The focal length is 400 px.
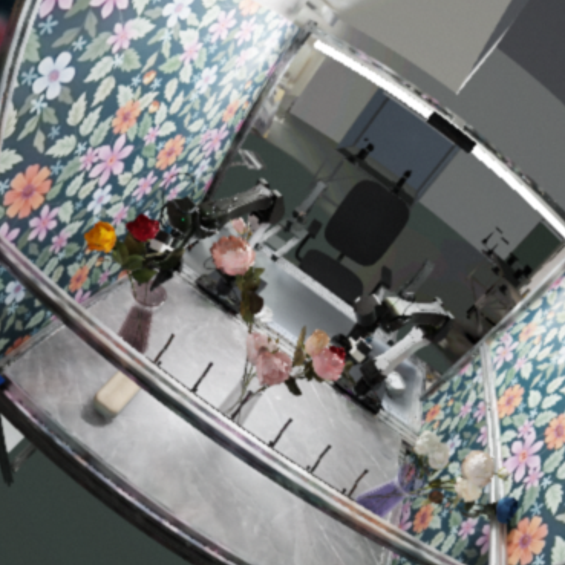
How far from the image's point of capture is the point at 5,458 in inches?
42.25

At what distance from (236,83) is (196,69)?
25.3 centimetres

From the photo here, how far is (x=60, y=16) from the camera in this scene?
489mm

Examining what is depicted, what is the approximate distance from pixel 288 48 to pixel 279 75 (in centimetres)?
10.7

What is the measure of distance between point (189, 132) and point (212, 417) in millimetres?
884

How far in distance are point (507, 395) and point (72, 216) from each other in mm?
1316

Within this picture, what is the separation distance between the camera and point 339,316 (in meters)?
1.782

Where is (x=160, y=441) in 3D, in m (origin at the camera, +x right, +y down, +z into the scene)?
(-0.310, 0.380, 0.901)

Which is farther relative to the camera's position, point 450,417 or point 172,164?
point 450,417

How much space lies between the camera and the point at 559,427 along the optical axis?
2.452ft

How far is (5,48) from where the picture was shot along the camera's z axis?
1.432 ft

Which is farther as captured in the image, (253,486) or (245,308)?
(253,486)

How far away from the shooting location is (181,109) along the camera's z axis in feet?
3.311

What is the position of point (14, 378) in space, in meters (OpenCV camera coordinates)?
(-0.668, 0.204, 0.820)

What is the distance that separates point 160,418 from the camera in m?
0.952

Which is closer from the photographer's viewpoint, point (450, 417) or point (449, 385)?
point (450, 417)

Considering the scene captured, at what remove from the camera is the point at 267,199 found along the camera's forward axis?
1147 millimetres
